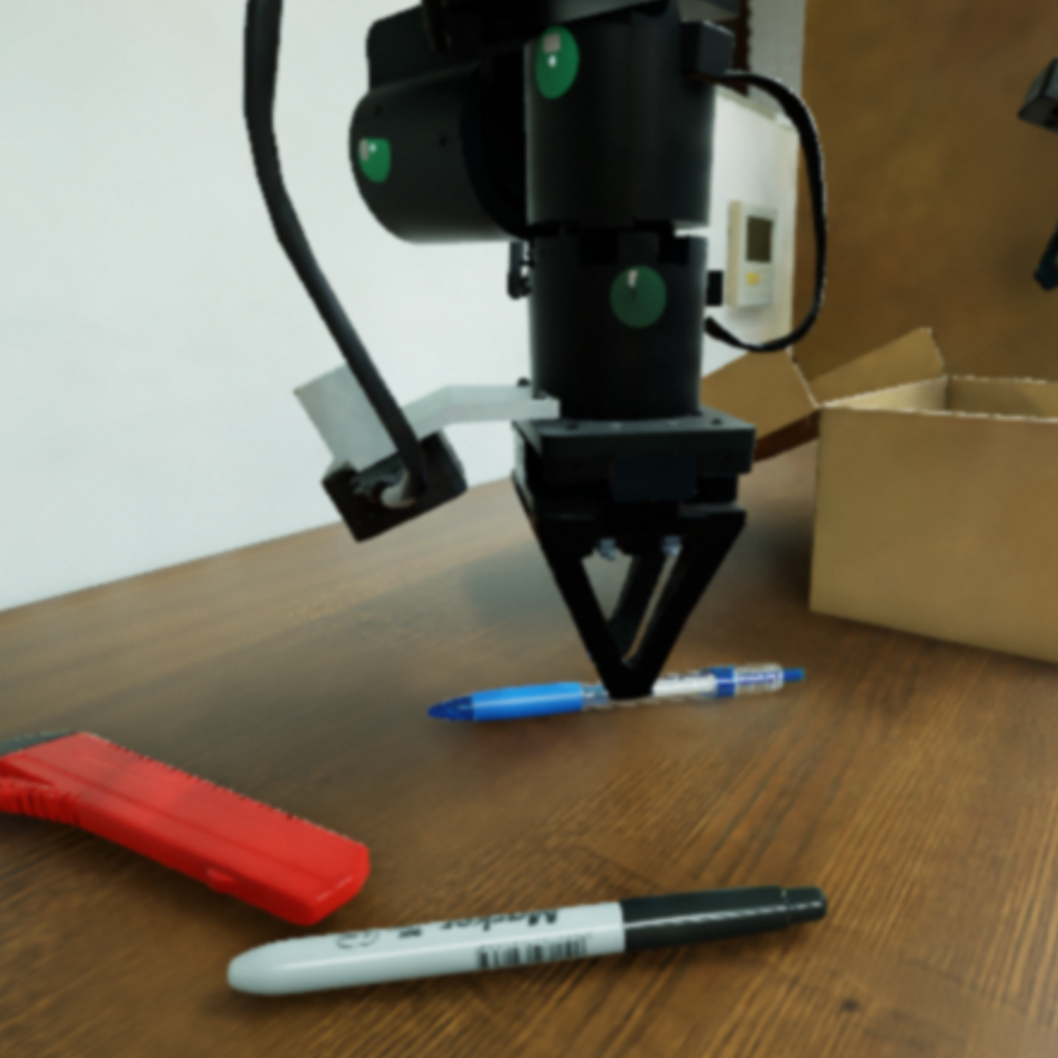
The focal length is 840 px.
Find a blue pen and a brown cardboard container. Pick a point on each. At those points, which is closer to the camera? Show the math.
Blue pen: pixel (544, 695), depth ≈ 31.0 cm
Brown cardboard container: pixel (1006, 513), depth ≈ 35.0 cm
Compare the depths: 31.0 < 35.0
Closer to the camera: blue pen
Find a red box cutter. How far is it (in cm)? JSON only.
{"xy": [274, 867], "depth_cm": 21.3}
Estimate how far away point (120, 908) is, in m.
0.216
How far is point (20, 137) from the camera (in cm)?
40.1
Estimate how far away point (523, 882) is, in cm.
22.5
